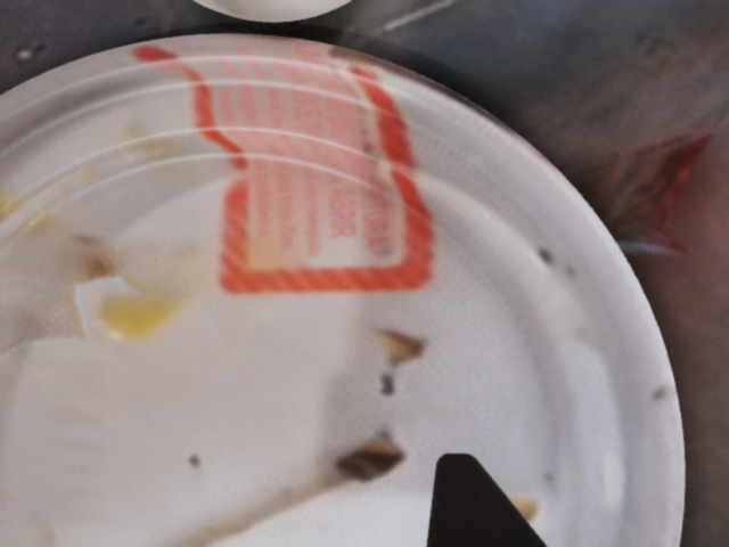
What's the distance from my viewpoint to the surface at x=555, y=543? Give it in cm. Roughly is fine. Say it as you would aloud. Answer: thirteen centimetres
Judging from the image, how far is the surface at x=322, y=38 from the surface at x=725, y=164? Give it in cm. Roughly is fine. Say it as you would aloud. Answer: nine centimetres
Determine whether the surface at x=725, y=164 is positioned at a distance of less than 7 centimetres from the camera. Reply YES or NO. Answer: NO
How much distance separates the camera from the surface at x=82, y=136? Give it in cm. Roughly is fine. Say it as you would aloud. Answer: thirteen centimetres
